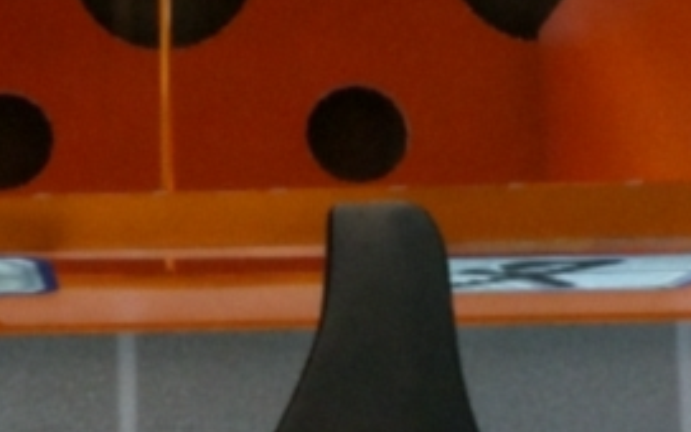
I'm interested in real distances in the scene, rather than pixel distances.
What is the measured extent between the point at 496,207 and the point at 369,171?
0.436 feet

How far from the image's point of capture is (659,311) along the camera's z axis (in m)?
0.282

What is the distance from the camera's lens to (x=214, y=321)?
0.276 metres

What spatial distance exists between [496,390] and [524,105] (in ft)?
0.160

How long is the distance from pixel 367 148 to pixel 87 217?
0.459 ft

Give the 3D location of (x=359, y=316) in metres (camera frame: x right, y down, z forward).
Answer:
(0.001, 0.006, 0.095)

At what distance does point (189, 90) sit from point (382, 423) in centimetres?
20.5

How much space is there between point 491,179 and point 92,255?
0.121 m

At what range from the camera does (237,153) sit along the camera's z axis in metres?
0.282

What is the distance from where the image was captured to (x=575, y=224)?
0.157 metres

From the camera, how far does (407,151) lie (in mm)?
285

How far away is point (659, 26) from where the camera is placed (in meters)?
0.220

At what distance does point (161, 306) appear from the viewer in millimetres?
240

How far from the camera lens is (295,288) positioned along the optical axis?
0.212 metres

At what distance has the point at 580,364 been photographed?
28.7 centimetres

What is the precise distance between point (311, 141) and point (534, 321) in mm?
49

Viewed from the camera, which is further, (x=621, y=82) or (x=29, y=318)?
(x=29, y=318)

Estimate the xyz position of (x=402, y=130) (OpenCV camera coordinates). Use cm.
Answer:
(1.0, -1.5, 29.1)

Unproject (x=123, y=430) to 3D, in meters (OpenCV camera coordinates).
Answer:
(-0.038, 0.037, 0.278)
